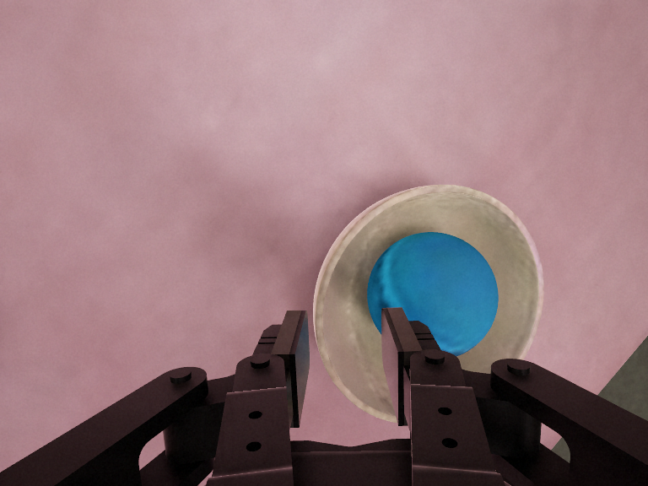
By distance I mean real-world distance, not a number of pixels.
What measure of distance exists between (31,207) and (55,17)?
87 mm

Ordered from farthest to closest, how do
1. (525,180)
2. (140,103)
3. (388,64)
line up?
(525,180), (388,64), (140,103)

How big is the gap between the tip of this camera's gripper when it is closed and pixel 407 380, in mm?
40

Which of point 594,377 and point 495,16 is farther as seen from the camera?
point 594,377

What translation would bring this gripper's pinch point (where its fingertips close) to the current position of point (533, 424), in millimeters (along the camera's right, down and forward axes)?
(40, 7, -50)

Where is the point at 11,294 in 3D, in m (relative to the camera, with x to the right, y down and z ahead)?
(-0.151, 0.025, 0.215)

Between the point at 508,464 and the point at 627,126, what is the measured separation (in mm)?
268

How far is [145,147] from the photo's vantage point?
0.218 metres

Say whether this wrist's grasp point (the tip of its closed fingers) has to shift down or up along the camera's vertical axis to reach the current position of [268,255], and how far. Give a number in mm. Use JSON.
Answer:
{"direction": "up", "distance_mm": 27}

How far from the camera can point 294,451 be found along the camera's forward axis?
0.082 metres

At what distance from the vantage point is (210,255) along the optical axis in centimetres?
23.5

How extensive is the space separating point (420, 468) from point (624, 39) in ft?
1.020

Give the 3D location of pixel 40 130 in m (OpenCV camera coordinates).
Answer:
(-0.131, -0.052, 0.206)

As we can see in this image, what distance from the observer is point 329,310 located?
22.8cm

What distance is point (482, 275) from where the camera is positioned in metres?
0.203

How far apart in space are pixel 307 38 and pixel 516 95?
0.128 m

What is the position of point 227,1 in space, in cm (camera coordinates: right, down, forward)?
(-4.7, -11.7, 21.4)

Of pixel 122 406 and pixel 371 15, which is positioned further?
pixel 371 15

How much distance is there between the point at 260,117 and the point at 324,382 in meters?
0.156

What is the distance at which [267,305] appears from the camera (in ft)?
0.812

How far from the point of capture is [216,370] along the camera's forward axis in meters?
0.247

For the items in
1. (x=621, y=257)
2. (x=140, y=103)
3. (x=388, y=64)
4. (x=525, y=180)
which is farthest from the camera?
(x=621, y=257)

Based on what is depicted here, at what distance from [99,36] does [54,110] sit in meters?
0.040

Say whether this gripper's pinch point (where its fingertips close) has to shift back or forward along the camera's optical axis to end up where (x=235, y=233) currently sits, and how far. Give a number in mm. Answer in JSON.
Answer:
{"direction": "forward", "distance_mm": 86}

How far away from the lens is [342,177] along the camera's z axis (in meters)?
0.244

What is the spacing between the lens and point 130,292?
0.228 meters

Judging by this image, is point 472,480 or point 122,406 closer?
point 472,480
